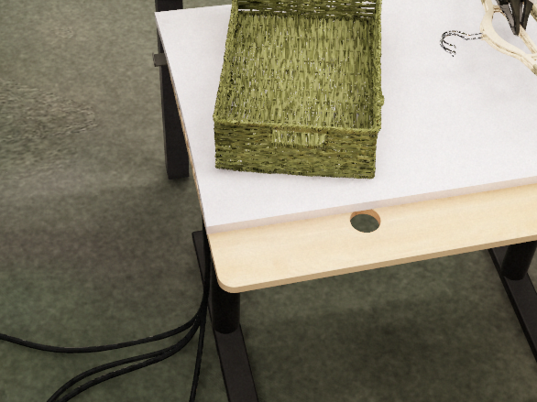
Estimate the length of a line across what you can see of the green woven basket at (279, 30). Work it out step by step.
Real span ≈ 26.1 cm
Edge pixels: (221, 65), (381, 75)
Apparent span = √((381 − 221)² + (75 − 65)²) = 160 px
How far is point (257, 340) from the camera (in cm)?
224.1
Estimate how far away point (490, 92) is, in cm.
185.2
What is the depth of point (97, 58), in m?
2.778
